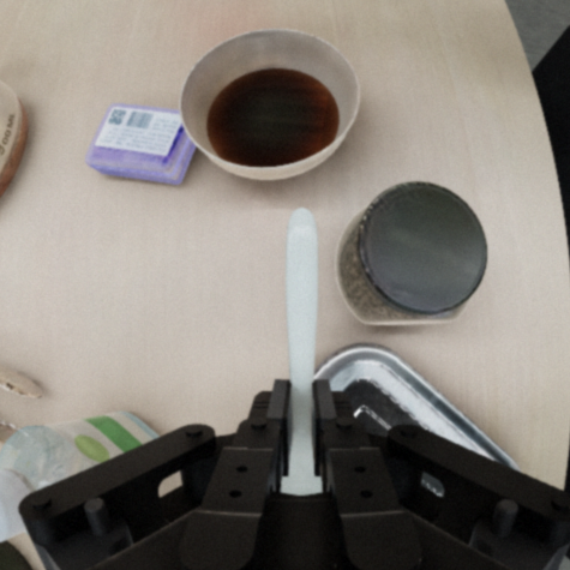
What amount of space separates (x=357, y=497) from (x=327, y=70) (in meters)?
0.278

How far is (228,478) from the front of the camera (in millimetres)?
74

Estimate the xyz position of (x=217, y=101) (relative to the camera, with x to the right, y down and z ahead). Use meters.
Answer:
(-0.052, -0.139, 0.274)

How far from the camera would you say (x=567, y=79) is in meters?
0.338

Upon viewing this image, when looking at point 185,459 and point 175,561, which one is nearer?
point 175,561

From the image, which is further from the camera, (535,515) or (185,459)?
(185,459)

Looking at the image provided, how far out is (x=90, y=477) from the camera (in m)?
0.078

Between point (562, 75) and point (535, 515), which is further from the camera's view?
point (562, 75)

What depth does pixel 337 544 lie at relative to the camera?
6.1cm

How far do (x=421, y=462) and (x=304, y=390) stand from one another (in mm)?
62

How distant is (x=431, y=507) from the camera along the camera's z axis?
93mm

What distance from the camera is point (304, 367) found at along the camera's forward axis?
5.65 inches

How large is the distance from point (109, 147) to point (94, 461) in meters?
0.218

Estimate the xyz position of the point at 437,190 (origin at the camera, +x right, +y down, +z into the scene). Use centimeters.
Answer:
(7.6, -4.9, 18.4)

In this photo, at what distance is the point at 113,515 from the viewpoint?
0.075 meters

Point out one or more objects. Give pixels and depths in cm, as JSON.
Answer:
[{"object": "coffee bowl", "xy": [235, 87], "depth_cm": 27.5}, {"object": "purple plastic box", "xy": [138, 139], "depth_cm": 26.4}]

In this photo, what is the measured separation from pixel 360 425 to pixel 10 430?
1.033 feet

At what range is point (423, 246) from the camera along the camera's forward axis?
18.1cm
